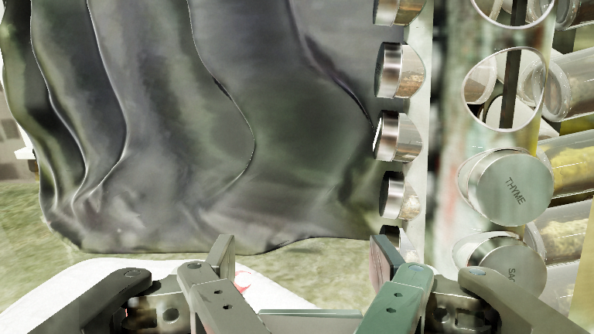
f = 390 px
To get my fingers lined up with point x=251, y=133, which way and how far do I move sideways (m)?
Left by 0.069 m

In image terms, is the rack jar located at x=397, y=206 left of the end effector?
Nope

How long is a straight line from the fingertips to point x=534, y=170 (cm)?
14.1 cm

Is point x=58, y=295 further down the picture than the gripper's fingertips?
Yep

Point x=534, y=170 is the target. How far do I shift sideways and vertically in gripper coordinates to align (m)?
Right by 0.131 m / up by 0.032 m

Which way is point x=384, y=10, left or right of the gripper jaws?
Right

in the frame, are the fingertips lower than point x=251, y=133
Yep

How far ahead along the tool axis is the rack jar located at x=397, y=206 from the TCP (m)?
0.154 m

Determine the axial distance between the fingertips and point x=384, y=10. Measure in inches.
4.7 in

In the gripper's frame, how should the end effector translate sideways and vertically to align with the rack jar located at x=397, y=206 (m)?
Right by 0.085 m / down by 0.017 m

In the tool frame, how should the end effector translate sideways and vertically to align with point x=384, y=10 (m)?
Right by 0.060 m / up by 0.137 m

